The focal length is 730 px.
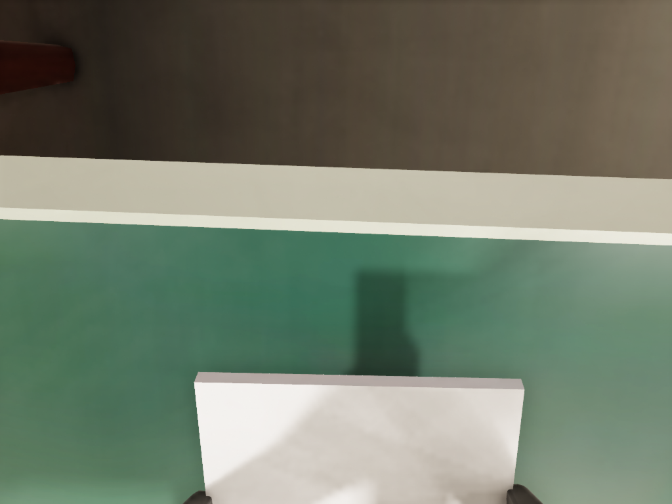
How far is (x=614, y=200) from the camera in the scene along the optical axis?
0.446ft

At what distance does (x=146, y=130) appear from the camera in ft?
2.900

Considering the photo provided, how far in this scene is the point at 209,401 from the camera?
0.099 m

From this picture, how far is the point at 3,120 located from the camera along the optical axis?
888 millimetres

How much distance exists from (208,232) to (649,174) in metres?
0.853

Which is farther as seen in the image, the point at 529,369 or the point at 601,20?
the point at 601,20

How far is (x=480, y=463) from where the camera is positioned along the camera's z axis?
0.101 meters

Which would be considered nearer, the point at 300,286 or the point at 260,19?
the point at 300,286

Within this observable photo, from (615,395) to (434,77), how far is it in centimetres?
74.4

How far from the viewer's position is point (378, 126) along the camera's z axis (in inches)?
34.16

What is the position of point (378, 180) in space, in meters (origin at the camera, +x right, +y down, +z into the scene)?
(0.008, -0.014, 0.144)

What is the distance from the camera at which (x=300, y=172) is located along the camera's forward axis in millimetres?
147

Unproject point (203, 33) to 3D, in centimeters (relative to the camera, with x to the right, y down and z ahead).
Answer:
(-15.2, -25.0, 83.4)

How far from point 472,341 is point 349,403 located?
1.61 inches

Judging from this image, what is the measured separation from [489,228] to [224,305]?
0.049 metres

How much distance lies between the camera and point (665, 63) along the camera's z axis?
82.2 centimetres

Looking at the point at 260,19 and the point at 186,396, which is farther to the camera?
the point at 260,19
